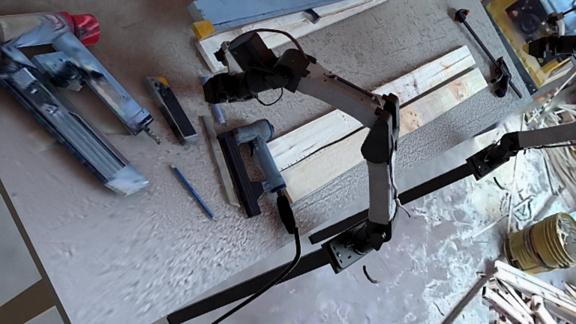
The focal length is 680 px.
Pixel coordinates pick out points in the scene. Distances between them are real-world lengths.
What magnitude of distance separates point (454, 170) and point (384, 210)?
884mm

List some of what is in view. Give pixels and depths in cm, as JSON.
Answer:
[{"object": "pale board", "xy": [363, 3], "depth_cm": 217.2}, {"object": "black bar clamp", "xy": [502, 68], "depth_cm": 263.1}]

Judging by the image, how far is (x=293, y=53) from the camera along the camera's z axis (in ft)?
4.730

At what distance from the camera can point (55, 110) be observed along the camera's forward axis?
1.317m

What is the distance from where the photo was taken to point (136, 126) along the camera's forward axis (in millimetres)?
1408

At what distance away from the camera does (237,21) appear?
168.1 cm

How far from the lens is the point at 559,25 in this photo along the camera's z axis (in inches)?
81.74

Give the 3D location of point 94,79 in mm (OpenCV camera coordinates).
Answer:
(-392, -168, 1384)

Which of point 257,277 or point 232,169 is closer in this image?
point 232,169

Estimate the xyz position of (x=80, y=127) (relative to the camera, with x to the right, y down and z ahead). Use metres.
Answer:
(-0.407, -0.068, 1.339)

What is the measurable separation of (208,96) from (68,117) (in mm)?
340

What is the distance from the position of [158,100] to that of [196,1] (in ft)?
0.901

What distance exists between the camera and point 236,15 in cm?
168.8

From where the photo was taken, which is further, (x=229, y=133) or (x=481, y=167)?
(x=481, y=167)

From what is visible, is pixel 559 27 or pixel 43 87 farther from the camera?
pixel 559 27

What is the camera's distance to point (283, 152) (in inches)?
67.07

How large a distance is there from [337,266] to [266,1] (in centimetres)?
70.7

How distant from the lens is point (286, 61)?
1.418m
